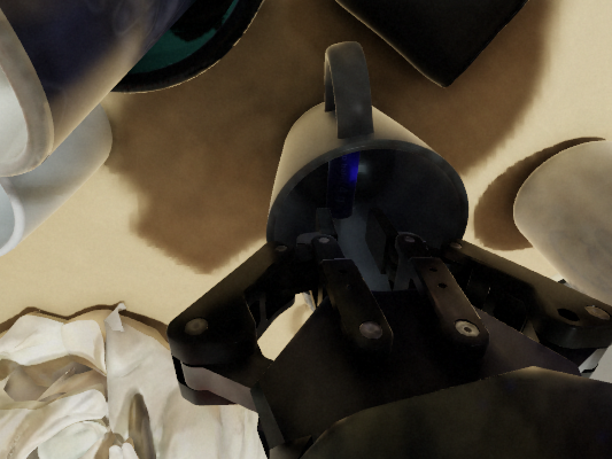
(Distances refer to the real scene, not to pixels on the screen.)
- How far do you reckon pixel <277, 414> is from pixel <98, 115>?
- ~185mm
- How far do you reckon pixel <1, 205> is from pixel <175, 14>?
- ~162mm
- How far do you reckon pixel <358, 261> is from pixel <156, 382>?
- ~211mm
